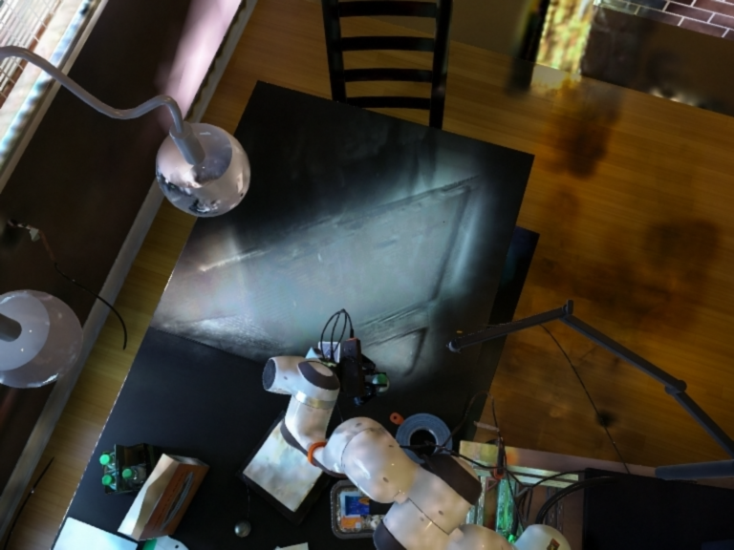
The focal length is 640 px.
Comparing the chair at (376, 6) with the spot at pixel (401, 465), the nearer to the camera is the spot at pixel (401, 465).
Comparing the spot at pixel (456, 270) with the spot at pixel (382, 478), the nearer to the camera is the spot at pixel (382, 478).
Comparing the spot at pixel (96, 513) with the spot at pixel (401, 184), the nearer to the camera is the spot at pixel (96, 513).
